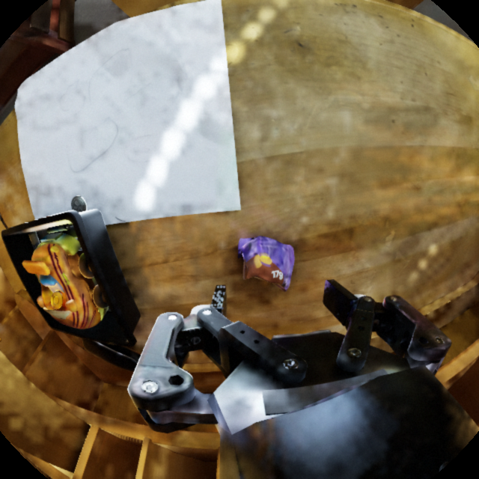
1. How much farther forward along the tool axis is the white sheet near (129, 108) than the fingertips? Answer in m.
0.016 m.
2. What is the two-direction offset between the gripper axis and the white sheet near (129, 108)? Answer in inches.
Left: 5.0 in / up: 6.2 in.
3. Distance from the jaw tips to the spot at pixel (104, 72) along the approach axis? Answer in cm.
0.8 cm.
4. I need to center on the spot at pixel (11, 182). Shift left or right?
Left.
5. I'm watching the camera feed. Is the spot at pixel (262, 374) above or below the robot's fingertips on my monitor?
Below.
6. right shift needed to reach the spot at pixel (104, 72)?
No.
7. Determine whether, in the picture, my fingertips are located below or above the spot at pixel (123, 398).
Above.
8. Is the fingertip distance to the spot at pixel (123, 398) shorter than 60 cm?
Yes.
